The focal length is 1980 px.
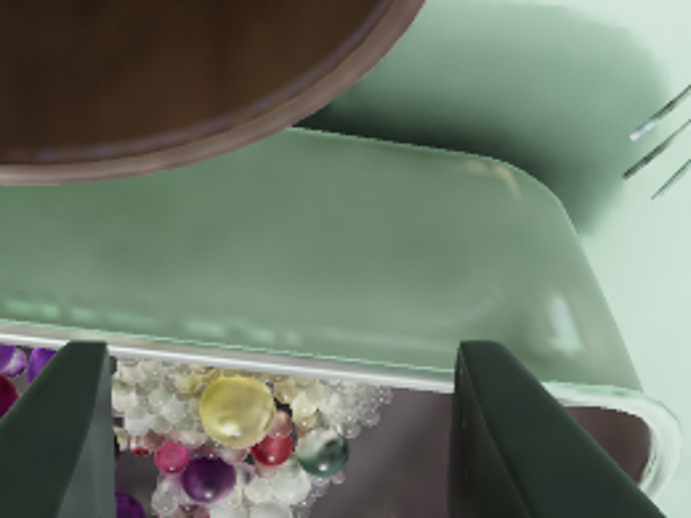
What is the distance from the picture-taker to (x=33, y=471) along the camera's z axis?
0.360 ft

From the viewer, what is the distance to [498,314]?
24.7 cm

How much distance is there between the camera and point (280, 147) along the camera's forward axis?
26.1cm

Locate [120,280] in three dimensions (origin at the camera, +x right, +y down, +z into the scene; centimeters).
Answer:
(-2.7, 0.3, 23.3)

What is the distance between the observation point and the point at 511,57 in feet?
0.86

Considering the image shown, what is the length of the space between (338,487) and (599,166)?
102 millimetres

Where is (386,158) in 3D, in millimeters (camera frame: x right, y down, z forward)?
(5, -13, 266)

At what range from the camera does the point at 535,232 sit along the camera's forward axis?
263mm

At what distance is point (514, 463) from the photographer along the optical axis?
11.2cm

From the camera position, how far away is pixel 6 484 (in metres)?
0.11

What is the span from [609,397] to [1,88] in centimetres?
9.7

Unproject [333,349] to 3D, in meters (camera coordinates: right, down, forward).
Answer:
(-0.001, 0.011, 0.234)

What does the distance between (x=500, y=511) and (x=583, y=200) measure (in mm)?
178

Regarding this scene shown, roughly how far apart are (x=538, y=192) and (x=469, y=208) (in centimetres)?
1.4

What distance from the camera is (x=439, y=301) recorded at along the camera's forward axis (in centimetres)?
24.6

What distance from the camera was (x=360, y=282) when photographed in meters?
0.24
